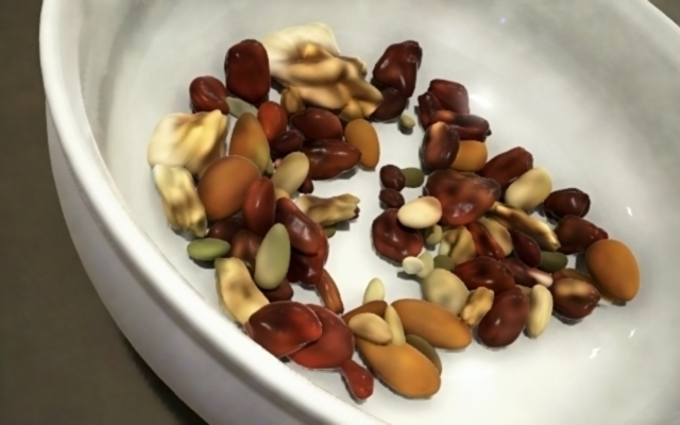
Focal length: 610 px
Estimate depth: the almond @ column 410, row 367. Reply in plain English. Measured from the camera, the almond @ column 410, row 367 is 133 mm away.
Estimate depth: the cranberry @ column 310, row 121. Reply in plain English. Measured from the camera, the cranberry @ column 310, row 121 is 169 mm away.
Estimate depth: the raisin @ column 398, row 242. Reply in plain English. Measured from the camera, the raisin @ column 398, row 242 is 160 mm away.
